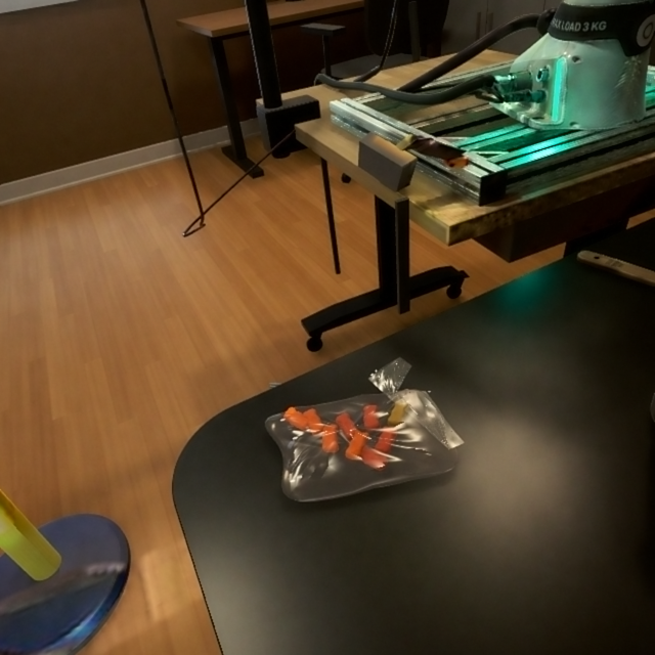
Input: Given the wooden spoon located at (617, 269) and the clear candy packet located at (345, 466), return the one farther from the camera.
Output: the wooden spoon
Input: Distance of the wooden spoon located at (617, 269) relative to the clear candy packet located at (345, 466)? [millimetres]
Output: ~392 mm
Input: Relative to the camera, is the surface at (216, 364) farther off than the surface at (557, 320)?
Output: yes
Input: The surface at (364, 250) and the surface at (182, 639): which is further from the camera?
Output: the surface at (364, 250)
